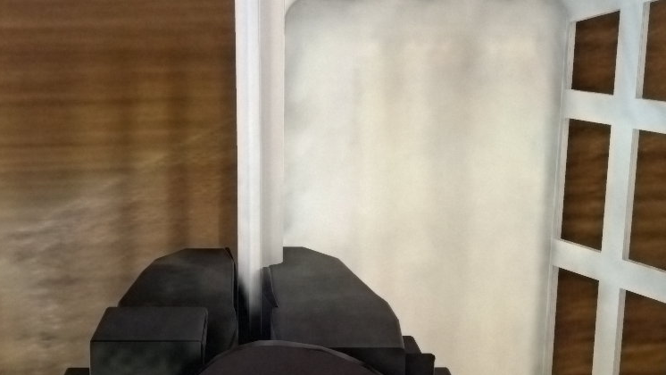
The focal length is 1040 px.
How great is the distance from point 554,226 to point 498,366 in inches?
1.26

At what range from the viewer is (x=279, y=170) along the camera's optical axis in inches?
5.76

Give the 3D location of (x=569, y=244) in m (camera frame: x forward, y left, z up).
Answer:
(0.217, -0.048, -0.012)

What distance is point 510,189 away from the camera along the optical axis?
21.7cm

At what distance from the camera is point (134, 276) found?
0.219 meters

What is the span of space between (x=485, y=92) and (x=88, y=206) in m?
0.085

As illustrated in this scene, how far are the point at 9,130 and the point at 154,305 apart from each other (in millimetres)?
94

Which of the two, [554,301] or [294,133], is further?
[554,301]

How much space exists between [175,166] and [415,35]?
56 millimetres

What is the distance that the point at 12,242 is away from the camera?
213 millimetres

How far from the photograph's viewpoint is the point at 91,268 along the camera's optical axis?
21.7 centimetres

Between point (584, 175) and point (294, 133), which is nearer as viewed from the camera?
point (294, 133)

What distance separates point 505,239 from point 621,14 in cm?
5.0

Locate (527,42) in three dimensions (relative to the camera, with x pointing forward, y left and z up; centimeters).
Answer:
(21.2, -3.9, 2.9)

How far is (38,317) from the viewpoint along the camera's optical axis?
217 millimetres

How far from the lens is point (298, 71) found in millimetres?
199

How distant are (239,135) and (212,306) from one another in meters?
0.024

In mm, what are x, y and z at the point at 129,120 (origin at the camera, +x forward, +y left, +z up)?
(213, 42, 14)

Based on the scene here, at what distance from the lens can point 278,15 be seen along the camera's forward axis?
142mm

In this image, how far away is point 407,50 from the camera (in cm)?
20.5
